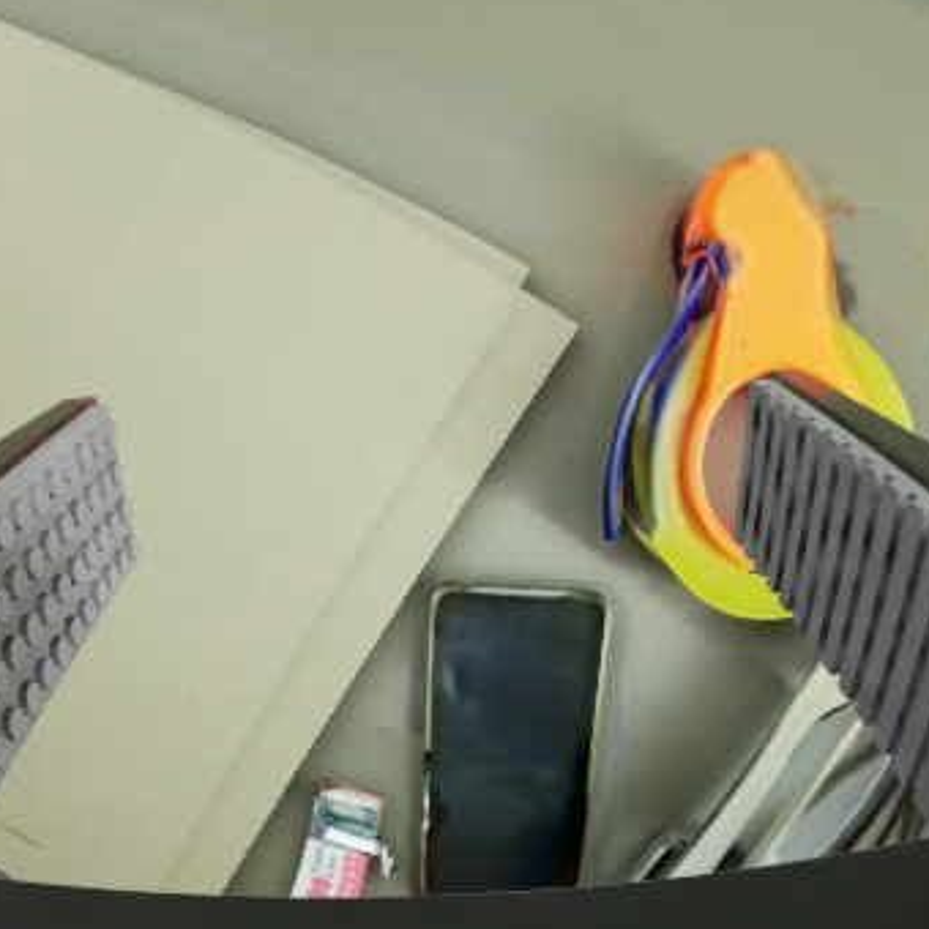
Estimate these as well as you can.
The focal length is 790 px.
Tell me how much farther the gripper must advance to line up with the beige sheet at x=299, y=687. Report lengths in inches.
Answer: Approximately 7.1 in.
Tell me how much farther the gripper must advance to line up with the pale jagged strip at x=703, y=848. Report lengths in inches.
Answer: Approximately 4.6 in.
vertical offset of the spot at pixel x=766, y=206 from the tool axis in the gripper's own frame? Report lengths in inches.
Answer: 1.2 in up.
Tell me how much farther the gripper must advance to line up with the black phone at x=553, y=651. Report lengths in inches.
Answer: Approximately 6.9 in.
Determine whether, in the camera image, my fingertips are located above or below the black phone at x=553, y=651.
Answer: Above.
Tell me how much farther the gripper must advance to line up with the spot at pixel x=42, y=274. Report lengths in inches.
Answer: Approximately 9.4 in.
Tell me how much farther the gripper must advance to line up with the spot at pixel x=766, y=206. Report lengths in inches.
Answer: Approximately 6.8 in.
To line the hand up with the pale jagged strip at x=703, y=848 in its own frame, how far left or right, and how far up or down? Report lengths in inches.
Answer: 4.4 in right, then 8.6 in down.
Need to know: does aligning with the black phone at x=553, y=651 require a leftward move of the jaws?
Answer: No
